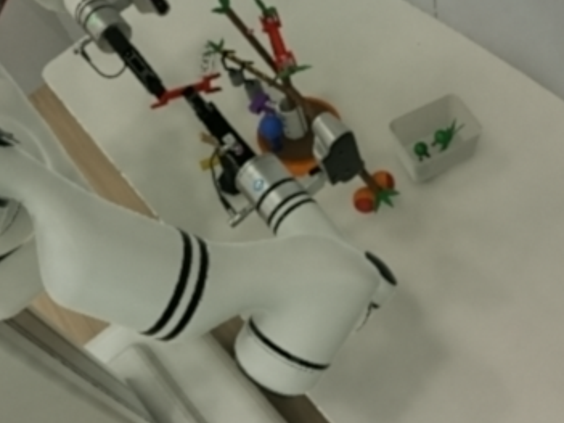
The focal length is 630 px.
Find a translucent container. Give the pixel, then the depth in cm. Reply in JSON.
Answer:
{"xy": [439, 113], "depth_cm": 92.5}

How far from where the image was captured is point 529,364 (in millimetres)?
752

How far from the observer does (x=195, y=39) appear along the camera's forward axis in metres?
1.16

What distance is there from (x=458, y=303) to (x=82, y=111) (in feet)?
2.42

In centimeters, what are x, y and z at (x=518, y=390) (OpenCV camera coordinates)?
(29.9, 22.0, 73.9)

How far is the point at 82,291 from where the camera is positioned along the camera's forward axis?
0.34 m

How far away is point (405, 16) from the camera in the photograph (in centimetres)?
109.2

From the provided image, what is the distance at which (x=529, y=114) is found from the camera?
36.98 inches

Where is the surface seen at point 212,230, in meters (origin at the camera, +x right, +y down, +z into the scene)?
(-0.102, 0.029, 0.935)

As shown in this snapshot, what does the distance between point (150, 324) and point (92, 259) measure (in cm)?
5.6

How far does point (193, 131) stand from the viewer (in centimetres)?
104.2

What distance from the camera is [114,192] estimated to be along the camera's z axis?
1.95 meters

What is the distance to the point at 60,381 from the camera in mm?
766
